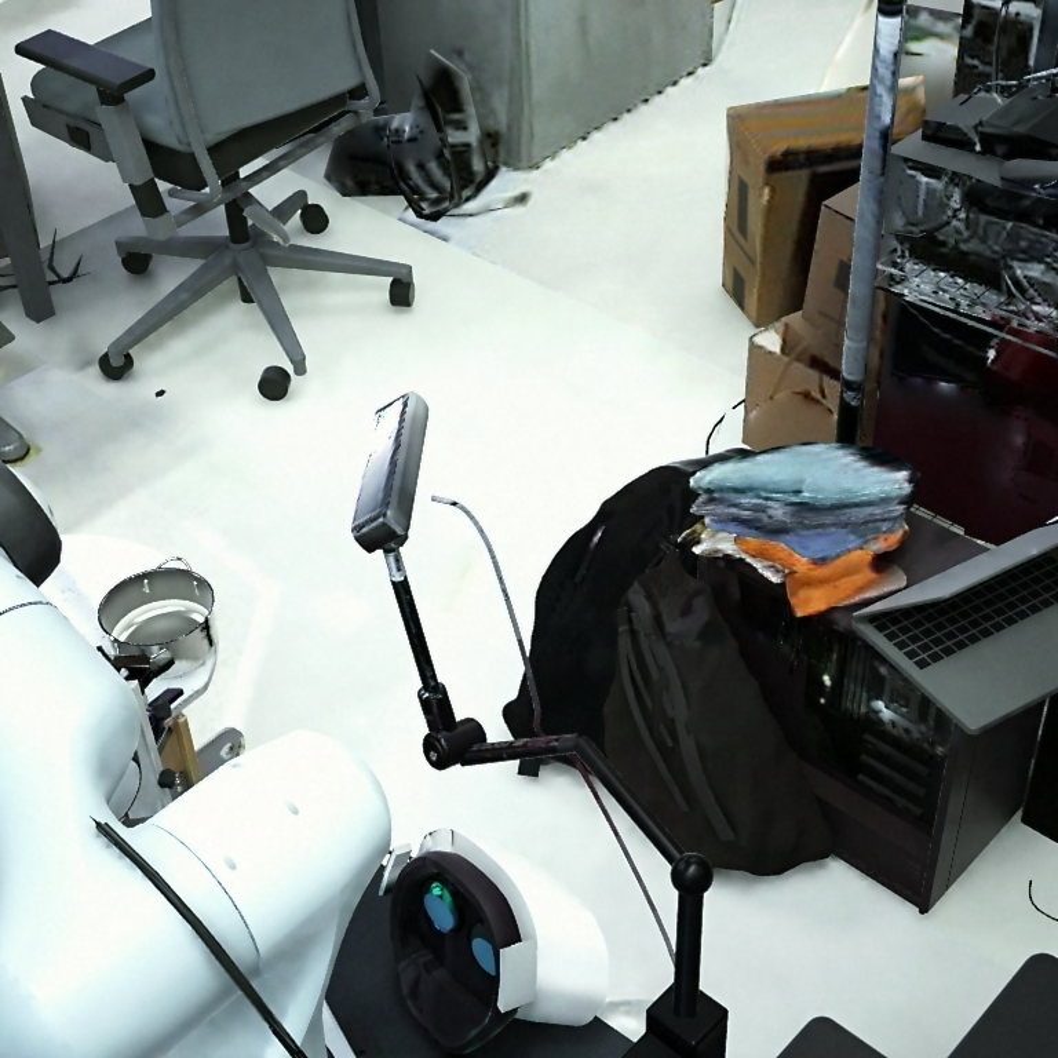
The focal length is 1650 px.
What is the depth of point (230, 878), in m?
0.891
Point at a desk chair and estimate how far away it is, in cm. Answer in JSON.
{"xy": [207, 106], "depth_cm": 291.9}
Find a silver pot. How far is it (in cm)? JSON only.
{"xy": [166, 617], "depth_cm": 190.4}
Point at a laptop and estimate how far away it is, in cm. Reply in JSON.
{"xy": [980, 667], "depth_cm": 196.0}
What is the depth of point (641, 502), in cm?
232.1
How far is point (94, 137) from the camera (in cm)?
305.8
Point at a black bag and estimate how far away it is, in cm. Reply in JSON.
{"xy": [688, 706], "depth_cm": 212.6}
